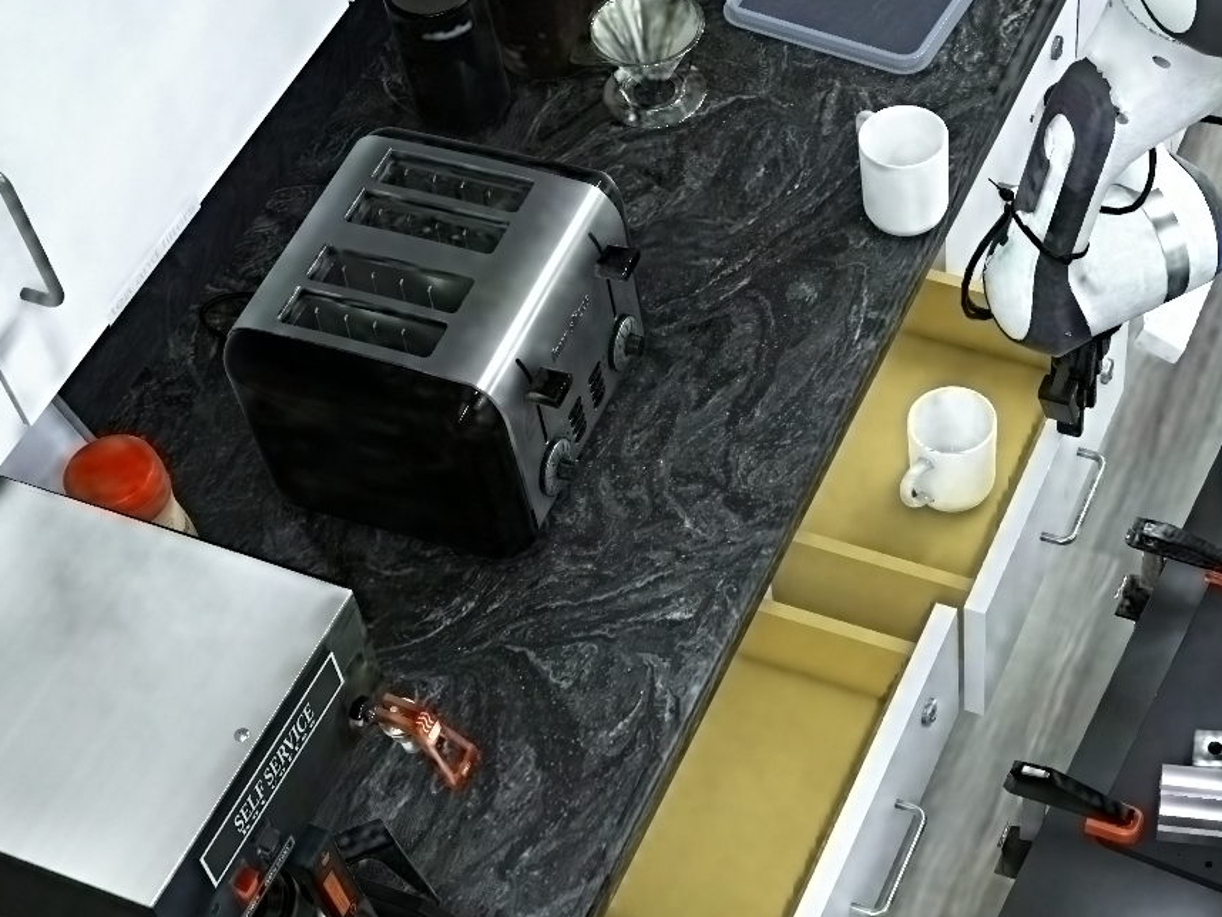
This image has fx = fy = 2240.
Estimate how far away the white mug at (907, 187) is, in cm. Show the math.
Real size ≈ 11.3 cm
Endpoints: (899, 105), (912, 234)
Size in pixels = √((912 - 899)² + (234 - 105)²) = 130 px
Depth = focal length × real size / size in pixels = 2240 × 11.3 / 130 = 194.7 cm
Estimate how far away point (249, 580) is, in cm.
127.7
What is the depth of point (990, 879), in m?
2.63
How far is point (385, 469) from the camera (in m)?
1.77
